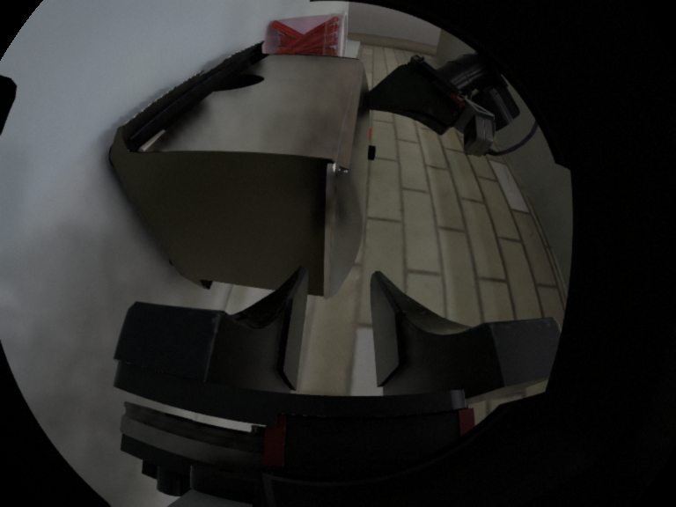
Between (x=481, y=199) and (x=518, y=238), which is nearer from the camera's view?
(x=518, y=238)

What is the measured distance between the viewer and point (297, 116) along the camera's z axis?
0.466 feet

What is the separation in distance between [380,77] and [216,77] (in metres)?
1.081

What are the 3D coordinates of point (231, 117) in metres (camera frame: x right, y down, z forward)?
(-0.064, -0.082, 0.139)

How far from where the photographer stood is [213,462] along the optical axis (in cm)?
3.0

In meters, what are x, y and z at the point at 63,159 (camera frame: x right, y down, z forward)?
(-0.153, -0.052, 0.086)

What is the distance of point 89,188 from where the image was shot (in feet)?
0.366

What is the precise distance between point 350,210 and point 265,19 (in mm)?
384

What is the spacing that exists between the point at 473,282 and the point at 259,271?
386 millimetres

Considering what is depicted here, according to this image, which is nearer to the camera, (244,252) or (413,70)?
(244,252)

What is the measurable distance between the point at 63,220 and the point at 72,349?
3.13 inches

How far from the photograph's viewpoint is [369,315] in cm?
39.3

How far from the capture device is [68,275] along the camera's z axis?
0.332 ft

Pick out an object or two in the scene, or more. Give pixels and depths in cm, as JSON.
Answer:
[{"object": "silver metallic box", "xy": [341, 187], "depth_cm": 12.6}]

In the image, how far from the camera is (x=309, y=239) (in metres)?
0.159

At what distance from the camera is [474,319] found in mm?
393

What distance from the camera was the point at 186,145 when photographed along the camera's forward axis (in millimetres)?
119

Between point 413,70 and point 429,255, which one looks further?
point 429,255
